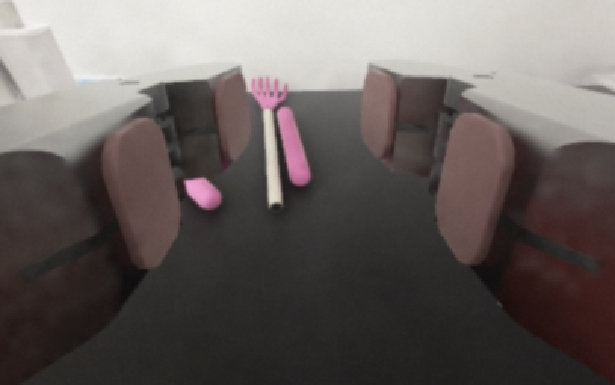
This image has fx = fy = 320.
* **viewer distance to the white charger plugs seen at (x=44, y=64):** 23.4 centimeters.
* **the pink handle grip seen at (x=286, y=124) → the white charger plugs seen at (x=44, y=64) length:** 18.0 centimeters.
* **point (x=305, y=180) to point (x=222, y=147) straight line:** 9.7 centimeters.
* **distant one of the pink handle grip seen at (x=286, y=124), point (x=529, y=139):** The pink handle grip seen at (x=286, y=124).
